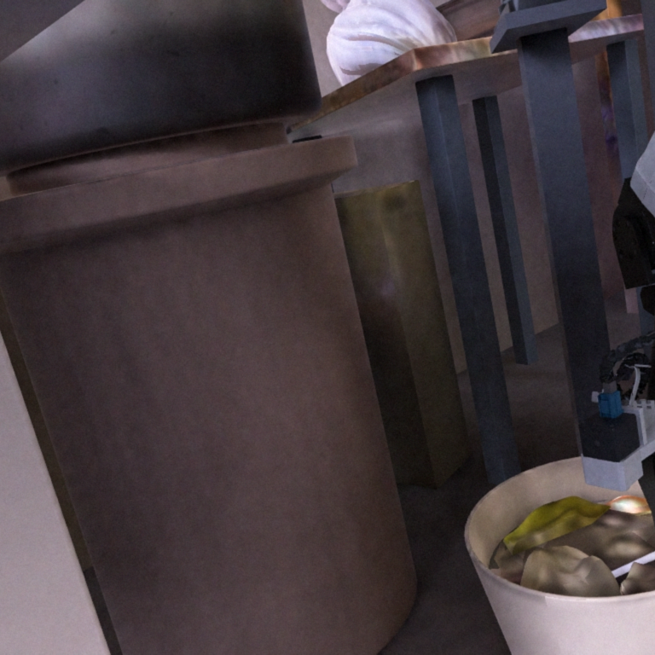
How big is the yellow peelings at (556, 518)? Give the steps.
True size ≈ 8.8 cm
Opposite edges: (504, 539), (595, 503)
Size in pixels = √((595 − 504)² + (539 − 503)²) = 98 px
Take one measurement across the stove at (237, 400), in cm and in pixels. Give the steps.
True size ≈ 27.5 cm
Opposite edges: (47, 427), (373, 381)
Size in pixels = √((373 − 47)² + (427 − 381)²) = 329 px
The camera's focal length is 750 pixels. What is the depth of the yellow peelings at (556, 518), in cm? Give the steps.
Distance from the camera = focal length × true size / size in pixels = 750 × 8.8 / 98 = 67.3 cm
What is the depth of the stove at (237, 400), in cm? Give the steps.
Distance from the camera = focal length × true size / size in pixels = 750 × 27.5 / 329 = 62.7 cm
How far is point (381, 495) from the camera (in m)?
0.698
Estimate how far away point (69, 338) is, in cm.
56.8
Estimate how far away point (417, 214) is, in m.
0.959
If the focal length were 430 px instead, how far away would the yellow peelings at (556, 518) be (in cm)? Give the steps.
Distance from the camera = focal length × true size / size in pixels = 430 × 8.8 / 98 = 38.6 cm
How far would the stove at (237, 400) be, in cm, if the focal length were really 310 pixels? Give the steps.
Distance from the camera = focal length × true size / size in pixels = 310 × 27.5 / 329 = 25.9 cm
